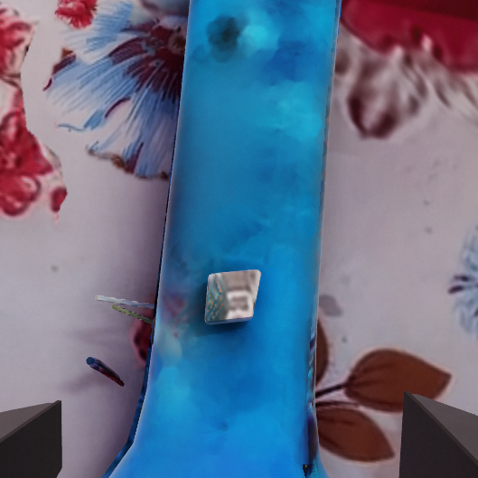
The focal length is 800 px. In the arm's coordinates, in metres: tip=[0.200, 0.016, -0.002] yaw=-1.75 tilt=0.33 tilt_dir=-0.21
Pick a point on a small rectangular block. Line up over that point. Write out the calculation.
Small rectangular block: pixel (234, 296)
Where the gripper would land: (228, 391)
Error right in the image: about 0.002 m
Error up in the image: about 0.020 m
Image right, in the arm's axes = (cos(yaw), sin(yaw)) = (cos(-1.75), sin(-1.75)) = (-0.178, -0.984)
Image up, in the arm's axes = (-sin(yaw), cos(yaw)) = (0.984, -0.178)
Move = error right * image right + error up * image up = 0.002 * (-0.178, -0.984) + 0.020 * (0.984, -0.178) = (0.019, -0.006) m
Target = tip + move = (0.200, 0.016) + (0.019, -0.006) = (0.219, 0.010) m
Distance to move = sqrt(0.019^2 + (-0.006)^2) = 0.01992 m
Lined up already (within 0.02 m)? 0.01992 < 0.02, so yes
